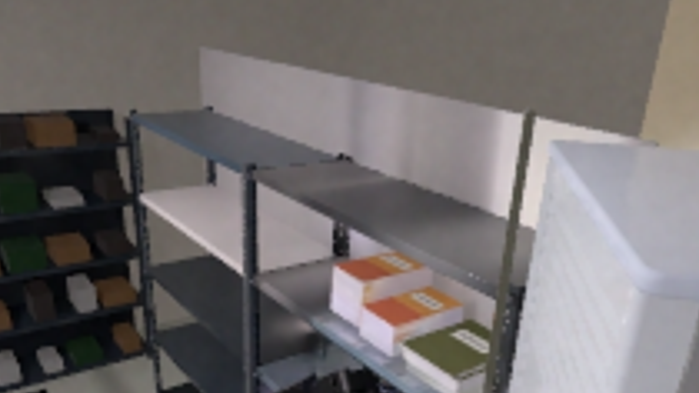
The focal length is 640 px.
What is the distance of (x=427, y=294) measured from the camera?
190.6 centimetres

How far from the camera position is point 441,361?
1.552 meters

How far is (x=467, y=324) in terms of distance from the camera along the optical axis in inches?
69.00

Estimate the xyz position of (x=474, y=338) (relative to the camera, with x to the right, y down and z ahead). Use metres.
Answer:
(0.339, 0.387, 1.678)

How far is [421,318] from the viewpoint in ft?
5.750

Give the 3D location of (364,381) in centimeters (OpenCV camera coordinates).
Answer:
(4.6, 55.0, 182.8)

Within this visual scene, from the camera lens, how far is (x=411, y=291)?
192.5 cm

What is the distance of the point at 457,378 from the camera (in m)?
1.496

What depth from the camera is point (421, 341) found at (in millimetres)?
1648

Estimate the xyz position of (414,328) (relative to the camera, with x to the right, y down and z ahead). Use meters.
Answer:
(0.183, 0.373, 1.745)

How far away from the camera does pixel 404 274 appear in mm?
1922

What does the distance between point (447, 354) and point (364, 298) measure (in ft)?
1.157

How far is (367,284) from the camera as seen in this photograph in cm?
184.6
